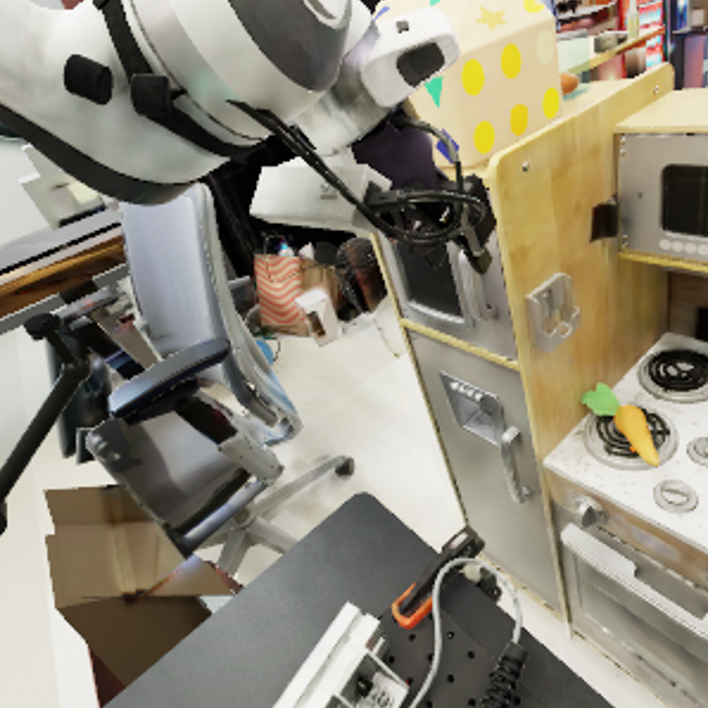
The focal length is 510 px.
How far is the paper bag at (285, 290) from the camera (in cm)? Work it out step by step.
Real size ≈ 41.1 cm
Edges: (256, 294), (339, 285)
Size in the image = √((339 - 256)² + (294 - 285)²) = 83 px
Depth = focal length · real size / size in the image = 510 · 41.1 / 83 = 252.5 cm
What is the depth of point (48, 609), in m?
1.502
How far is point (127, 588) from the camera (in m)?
0.807
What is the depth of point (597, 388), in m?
0.799
